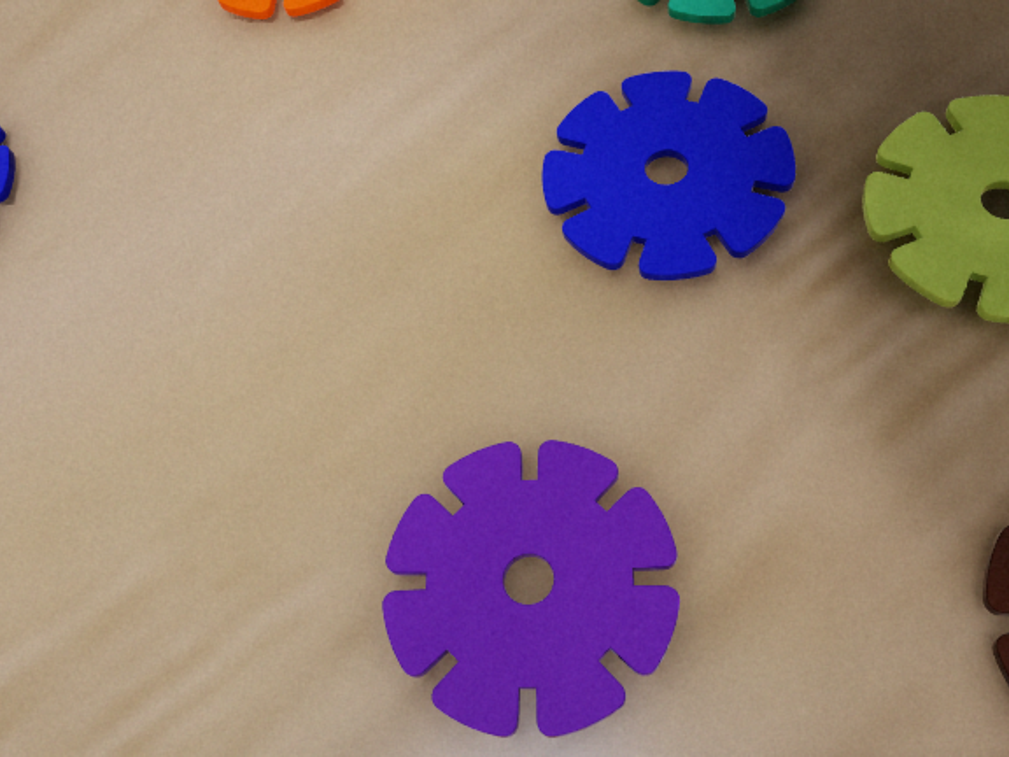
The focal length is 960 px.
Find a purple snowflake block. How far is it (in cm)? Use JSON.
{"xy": [473, 544], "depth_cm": 10.8}
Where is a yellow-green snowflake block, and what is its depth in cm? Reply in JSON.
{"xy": [939, 183], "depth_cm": 12.0}
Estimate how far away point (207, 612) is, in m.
0.112
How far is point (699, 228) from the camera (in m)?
0.122
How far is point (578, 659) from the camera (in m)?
0.101
